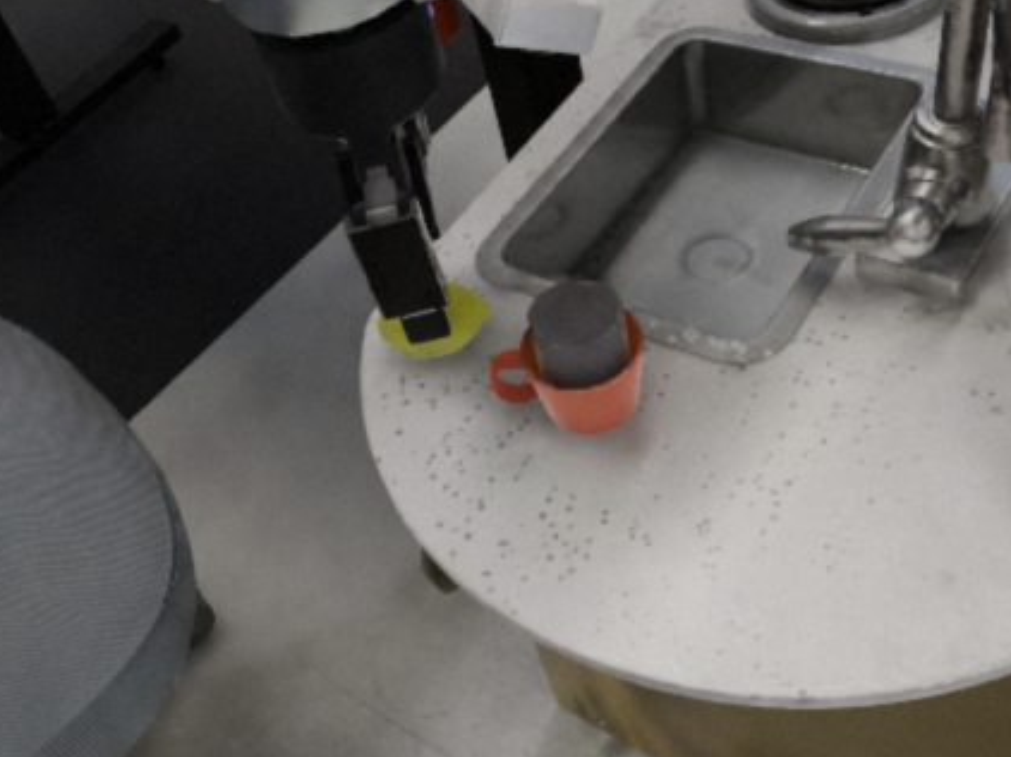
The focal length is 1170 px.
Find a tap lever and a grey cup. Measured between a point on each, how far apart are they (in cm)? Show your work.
Tap lever: pixel (918, 212), depth ≈ 53.5 cm
Grey cup: pixel (595, 329), depth ≈ 51.6 cm
Offset in the image plane ≈ 16.0 cm
Depth offset = 53.5 − 51.6 = 1.9 cm
Total distance = √(offset in the image plane² + depth offset²) = √(16.0² + 1.9²) = 16.1 cm
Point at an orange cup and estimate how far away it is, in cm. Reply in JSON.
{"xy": [602, 418], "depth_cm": 54.5}
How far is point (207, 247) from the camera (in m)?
1.624
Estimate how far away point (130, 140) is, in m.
1.840
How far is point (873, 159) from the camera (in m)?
0.727
